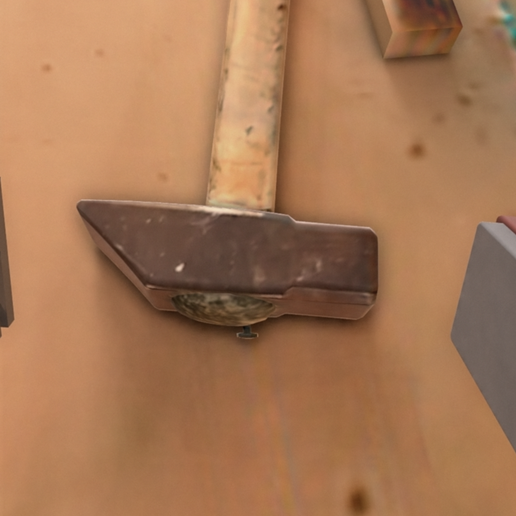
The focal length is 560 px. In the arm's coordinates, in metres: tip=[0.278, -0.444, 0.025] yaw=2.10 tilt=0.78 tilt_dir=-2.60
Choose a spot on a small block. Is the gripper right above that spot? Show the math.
Small block: pixel (430, 21)
Going straight down, the gripper lands at: (236, 352)
Gap right in the picture ≈ 0.049 m
Gap up in the picture ≈ 0.098 m
Picture right, in the arm's axes = (cos(yaw), sin(yaw)) = (cos(2.10), sin(2.10)) = (-0.505, 0.863)
Picture up, in the arm's axes = (-sin(yaw), cos(yaw)) = (-0.863, -0.505)
Move = gap right × picture right + gap up × picture up = 0.049 × (-0.505, 0.863) + 0.098 × (-0.863, -0.505) = (-0.109, -0.007) m
Target = tip + move = (0.278, -0.444) + (-0.109, -0.007) = (0.169, -0.451) m
Distance to move = √((-0.109)² + (-0.007)²) = 0.109 m
Lined up (within 0.02 m)? 0.109 ≥ 0.02, so no
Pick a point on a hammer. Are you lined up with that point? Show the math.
Hammer: pixel (184, 254)
Going straight down, the gripper lands at: (236, 352)
Gap right in the picture ≈ -0.012 m
Gap up in the picture ≈ 0.016 m
Picture right, in the arm's axes = (cos(yaw), sin(yaw)) = (cos(2.10), sin(2.10)) = (-0.505, 0.863)
Picture up, in the arm's axes = (-sin(yaw), cos(yaw)) = (-0.863, -0.505)
Move = gap right × picture right + gap up × picture up = -0.012 × (-0.505, 0.863) + 0.016 × (-0.863, -0.505) = (-0.008, -0.018) m
Target = tip + move = (0.278, -0.444) + (-0.008, -0.018) = (0.270, -0.462) m
Distance to move = √((-0.008)² + (-0.018)²) = 0.01970 m
Lined up (within 0.02 m)? 0.01970 < 0.02, so yes
